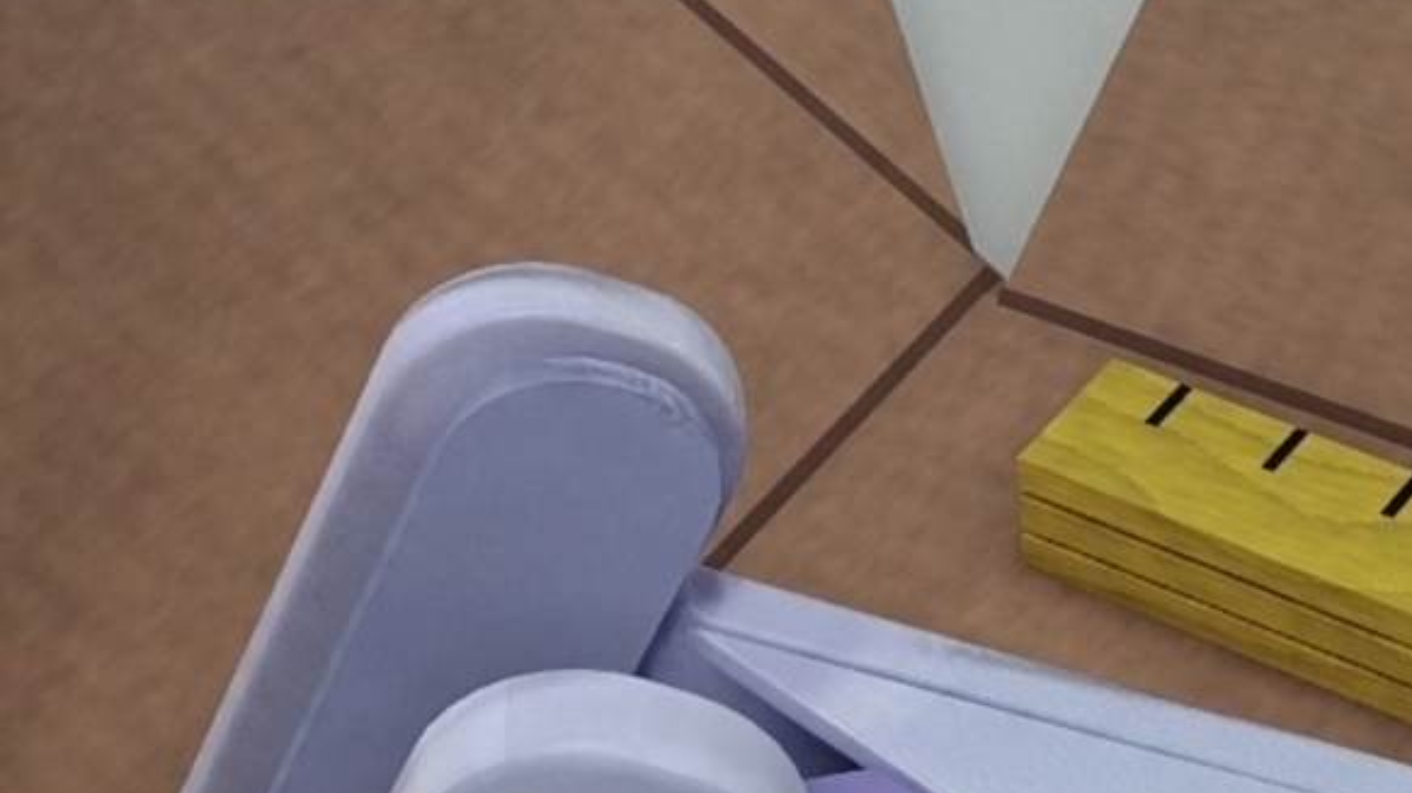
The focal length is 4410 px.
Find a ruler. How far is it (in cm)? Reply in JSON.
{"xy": [1321, 558], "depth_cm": 37.6}
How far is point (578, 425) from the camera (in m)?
0.285
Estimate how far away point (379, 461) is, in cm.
28.9
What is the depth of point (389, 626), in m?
0.296
